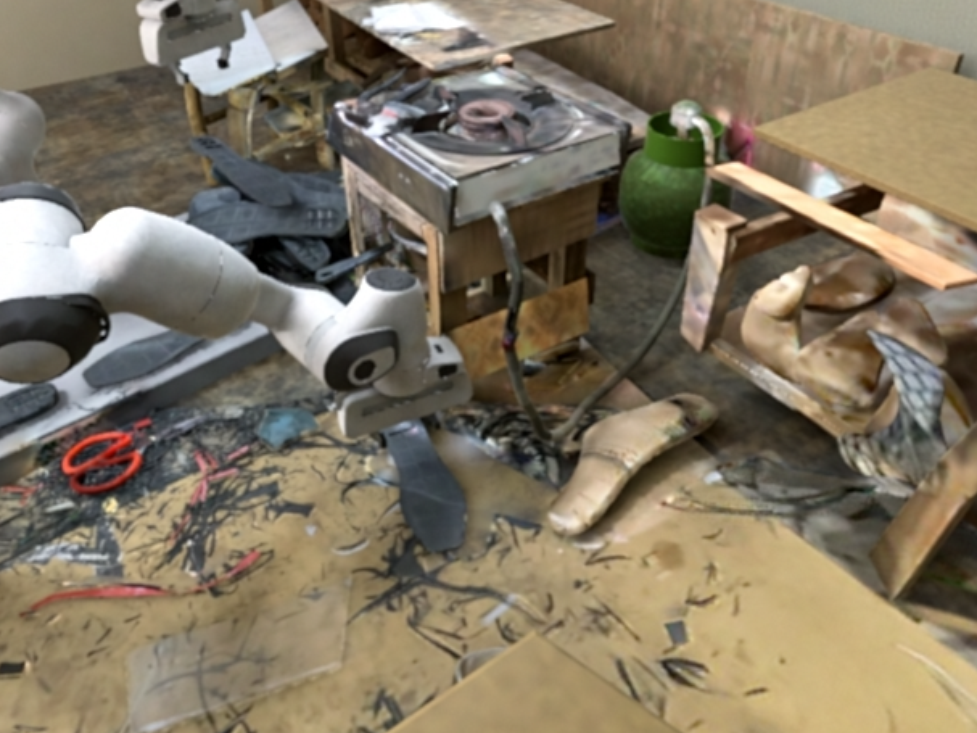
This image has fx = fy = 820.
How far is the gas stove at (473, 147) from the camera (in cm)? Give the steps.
True size ≈ 37.4 cm
Opposite edges: (368, 174), (610, 114)
Apparent size = √((610 − 368)² + (174 − 114)²) = 249 px
Depth = focal length × true size ÷ apparent size = 820 × 37.4 ÷ 249 = 123.2 cm
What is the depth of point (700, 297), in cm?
122.5
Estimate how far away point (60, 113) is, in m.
2.525
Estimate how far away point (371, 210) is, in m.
1.394
